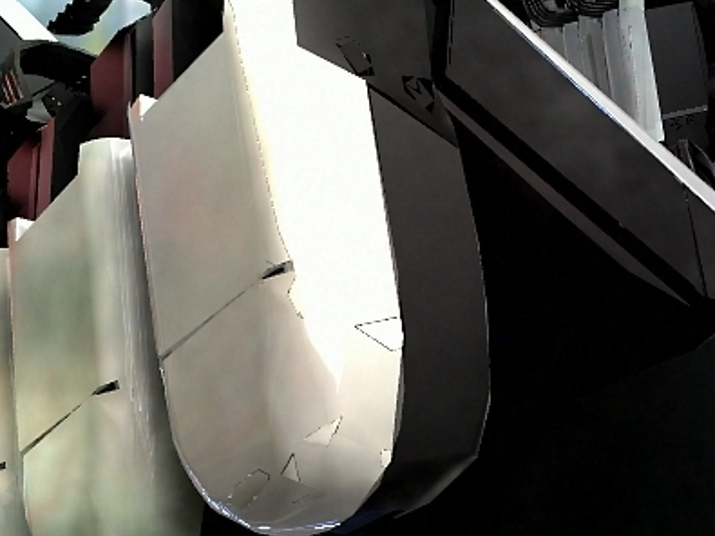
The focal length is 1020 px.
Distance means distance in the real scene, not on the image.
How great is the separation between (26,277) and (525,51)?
4.5cm

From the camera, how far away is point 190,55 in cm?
7.8

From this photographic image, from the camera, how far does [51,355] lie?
7.3 cm

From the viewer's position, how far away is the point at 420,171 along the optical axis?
66 mm

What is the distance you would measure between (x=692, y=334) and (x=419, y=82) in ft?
0.132

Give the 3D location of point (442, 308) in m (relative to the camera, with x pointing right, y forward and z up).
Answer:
(0.005, 0.061, -0.002)

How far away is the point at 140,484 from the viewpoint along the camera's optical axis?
0.212ft

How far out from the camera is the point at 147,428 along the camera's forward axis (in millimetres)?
66

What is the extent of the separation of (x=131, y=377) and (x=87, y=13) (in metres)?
0.042

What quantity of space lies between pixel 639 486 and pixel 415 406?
2.7 centimetres

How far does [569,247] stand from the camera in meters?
0.081

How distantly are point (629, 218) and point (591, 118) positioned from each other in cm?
1.1

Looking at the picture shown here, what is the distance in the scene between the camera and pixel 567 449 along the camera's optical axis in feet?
0.272

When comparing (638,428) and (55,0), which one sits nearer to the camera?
(638,428)

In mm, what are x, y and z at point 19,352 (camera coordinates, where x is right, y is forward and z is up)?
(-25, 76, -6)

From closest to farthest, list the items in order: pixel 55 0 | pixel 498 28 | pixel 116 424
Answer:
pixel 116 424 < pixel 498 28 < pixel 55 0

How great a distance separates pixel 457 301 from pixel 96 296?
2.5cm

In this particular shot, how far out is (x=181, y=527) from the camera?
6.5 centimetres

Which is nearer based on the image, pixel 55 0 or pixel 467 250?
pixel 467 250

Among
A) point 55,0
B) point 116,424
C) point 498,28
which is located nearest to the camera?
point 116,424

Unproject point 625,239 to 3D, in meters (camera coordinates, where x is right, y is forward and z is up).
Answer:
(0.022, 0.083, 0.002)

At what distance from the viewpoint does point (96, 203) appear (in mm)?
73

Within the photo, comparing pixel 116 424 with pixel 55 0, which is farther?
pixel 55 0
